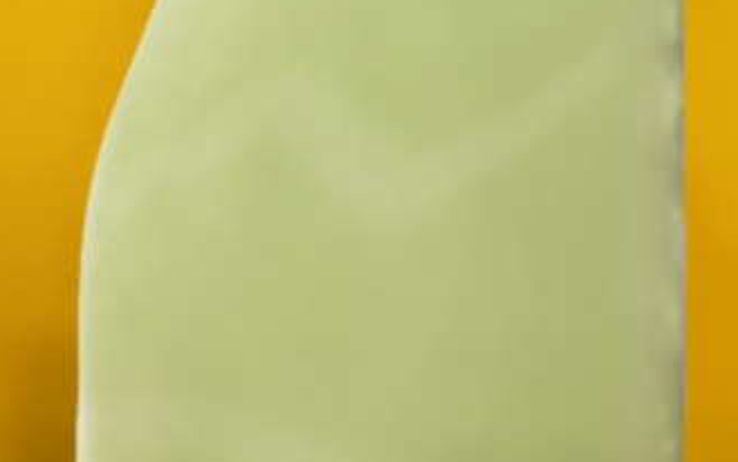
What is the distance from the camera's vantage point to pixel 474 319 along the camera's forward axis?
9.1 cm

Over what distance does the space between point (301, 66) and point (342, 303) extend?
20mm

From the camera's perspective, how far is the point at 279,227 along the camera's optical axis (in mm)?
102

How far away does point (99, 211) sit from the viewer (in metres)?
0.128

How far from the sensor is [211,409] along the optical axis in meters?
0.104

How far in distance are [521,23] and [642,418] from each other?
0.030m

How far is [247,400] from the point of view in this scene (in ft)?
0.334

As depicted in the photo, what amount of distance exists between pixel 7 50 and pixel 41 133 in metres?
0.013

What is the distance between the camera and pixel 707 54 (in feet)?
0.617

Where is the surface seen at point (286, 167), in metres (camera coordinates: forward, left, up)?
(0.102, 0.007, 0.005)

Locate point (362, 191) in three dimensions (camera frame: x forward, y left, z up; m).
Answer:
(0.097, 0.001, 0.003)

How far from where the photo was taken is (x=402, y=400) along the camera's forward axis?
0.094m

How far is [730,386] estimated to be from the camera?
197mm

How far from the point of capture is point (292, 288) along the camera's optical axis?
10.0 centimetres

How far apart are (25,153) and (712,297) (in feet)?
0.345

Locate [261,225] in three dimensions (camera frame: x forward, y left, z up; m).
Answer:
(0.103, 0.009, 0.000)

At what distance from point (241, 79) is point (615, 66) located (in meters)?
0.033

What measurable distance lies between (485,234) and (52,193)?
112 mm
